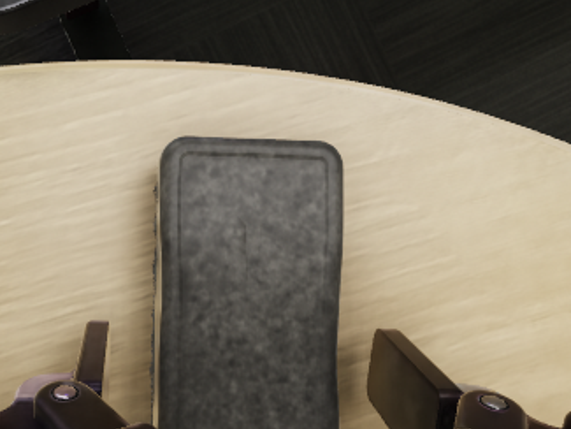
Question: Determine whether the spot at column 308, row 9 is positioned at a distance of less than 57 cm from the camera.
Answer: no

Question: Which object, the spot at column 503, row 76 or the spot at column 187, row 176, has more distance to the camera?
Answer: the spot at column 503, row 76

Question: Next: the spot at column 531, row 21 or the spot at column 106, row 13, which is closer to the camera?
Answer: the spot at column 106, row 13

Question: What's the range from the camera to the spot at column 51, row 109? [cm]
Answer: ~16.4 cm

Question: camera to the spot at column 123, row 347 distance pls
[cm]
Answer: ~16.6 cm

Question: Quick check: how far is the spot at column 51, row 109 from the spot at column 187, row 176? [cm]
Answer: ~5.4 cm

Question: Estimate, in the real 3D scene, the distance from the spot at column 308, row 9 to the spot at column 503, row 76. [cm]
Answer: ~32.9 cm

